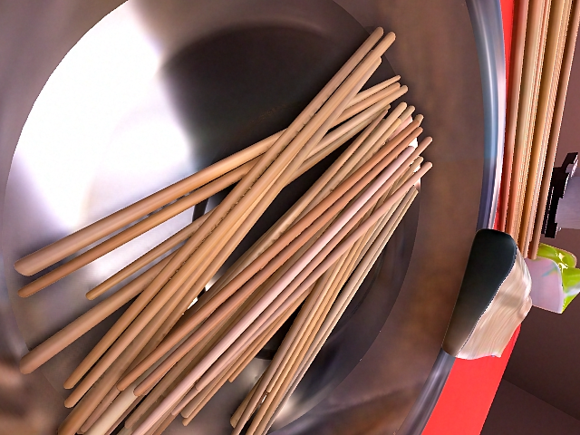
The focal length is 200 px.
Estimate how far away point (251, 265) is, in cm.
10.8
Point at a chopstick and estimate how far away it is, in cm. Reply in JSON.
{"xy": [40, 259], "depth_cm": 7.2}
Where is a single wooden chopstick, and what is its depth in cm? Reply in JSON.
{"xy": [276, 263], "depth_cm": 11.5}
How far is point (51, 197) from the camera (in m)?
0.076
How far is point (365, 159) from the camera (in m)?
0.156
